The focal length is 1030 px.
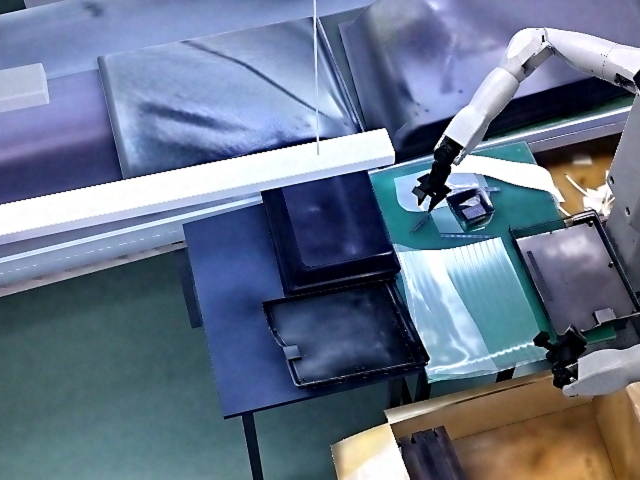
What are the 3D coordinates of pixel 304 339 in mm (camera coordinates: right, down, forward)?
(-47, 302, 3134)

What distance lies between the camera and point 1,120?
373.2 cm

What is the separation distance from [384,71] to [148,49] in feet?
2.870

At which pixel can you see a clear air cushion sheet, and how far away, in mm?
(466,302), 3269 mm

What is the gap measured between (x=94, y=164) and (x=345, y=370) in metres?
1.204

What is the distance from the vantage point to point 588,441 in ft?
11.251

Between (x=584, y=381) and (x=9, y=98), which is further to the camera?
(x=584, y=381)

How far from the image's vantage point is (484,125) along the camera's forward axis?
3242 millimetres

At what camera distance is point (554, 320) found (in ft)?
10.582

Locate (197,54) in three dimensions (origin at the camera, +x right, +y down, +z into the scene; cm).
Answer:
(-44.5, -67.4, 376.4)

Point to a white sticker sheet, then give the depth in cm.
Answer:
(534, 178), 353.5 cm

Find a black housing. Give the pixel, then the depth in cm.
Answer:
(594,271), 332.6 cm

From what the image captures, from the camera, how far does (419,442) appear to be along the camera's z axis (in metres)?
3.124

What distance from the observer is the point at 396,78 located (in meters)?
3.631

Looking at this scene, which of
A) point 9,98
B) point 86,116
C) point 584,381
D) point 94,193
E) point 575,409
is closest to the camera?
point 9,98

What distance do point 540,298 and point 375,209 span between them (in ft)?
1.935

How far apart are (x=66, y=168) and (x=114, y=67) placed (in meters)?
0.427

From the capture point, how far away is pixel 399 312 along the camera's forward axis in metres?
3.153

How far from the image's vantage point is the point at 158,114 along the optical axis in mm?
3610

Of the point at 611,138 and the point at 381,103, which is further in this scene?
the point at 611,138
